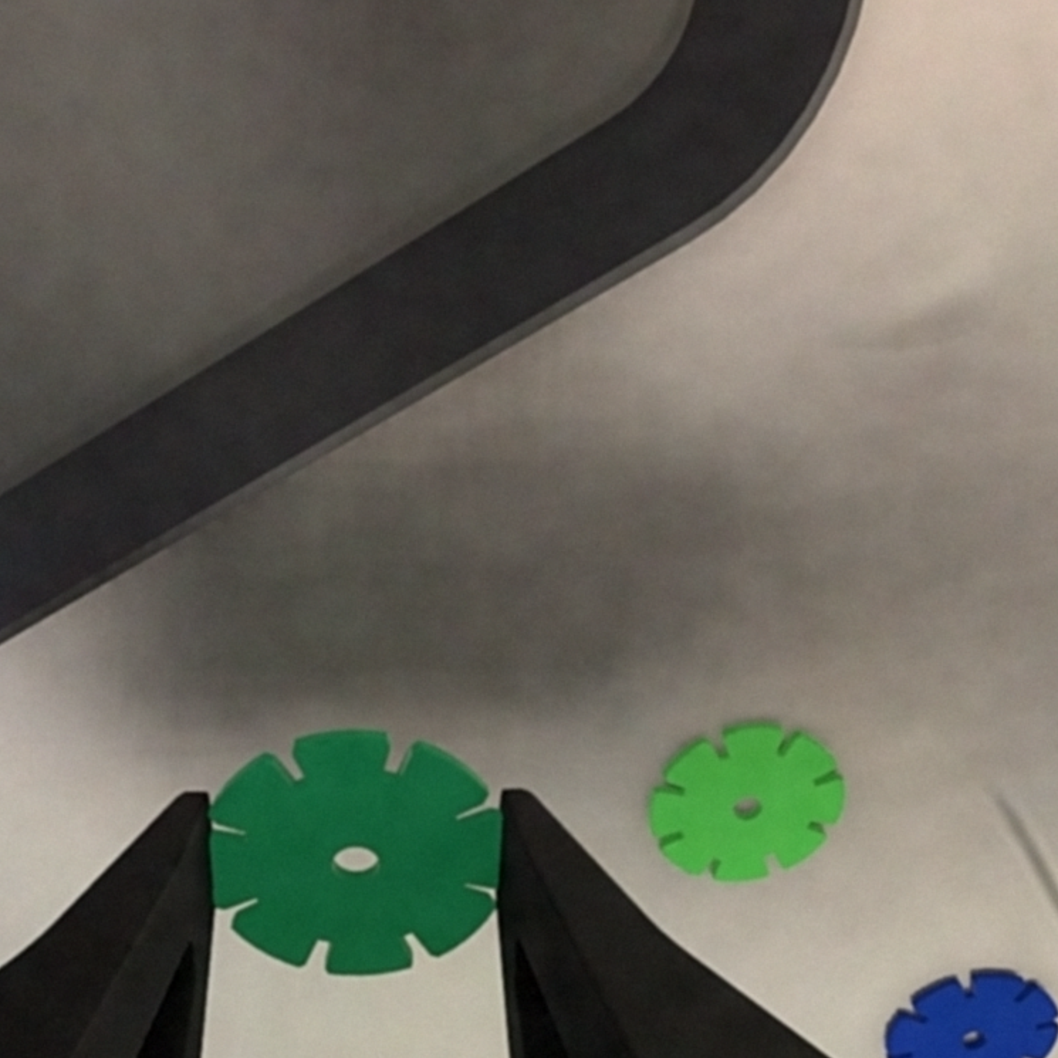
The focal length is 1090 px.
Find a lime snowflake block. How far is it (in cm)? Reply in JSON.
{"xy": [766, 780], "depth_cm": 18.0}
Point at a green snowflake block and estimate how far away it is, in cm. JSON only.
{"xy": [428, 866], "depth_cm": 11.4}
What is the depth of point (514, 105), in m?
0.135
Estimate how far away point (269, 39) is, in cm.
13.1
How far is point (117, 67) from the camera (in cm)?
13.2
